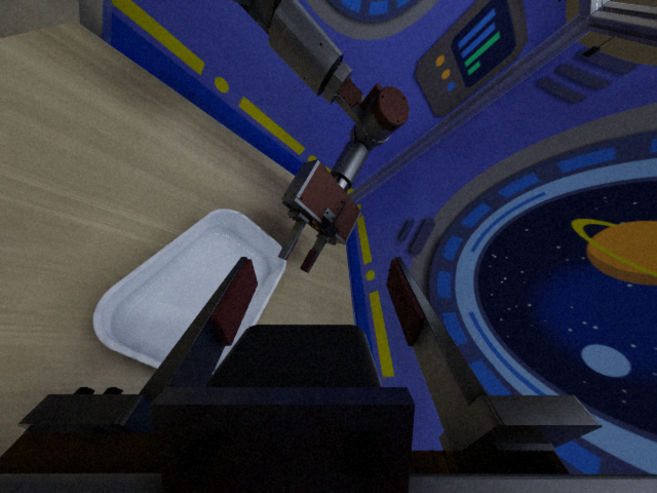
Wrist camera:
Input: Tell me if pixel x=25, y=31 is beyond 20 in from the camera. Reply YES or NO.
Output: YES
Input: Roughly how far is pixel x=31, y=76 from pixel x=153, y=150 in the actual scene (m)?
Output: 0.153 m
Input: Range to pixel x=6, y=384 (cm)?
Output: 17.7 cm
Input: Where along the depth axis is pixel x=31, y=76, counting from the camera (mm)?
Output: 286 mm
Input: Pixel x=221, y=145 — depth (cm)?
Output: 49.0 cm
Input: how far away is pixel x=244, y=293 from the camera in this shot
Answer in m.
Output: 0.107 m
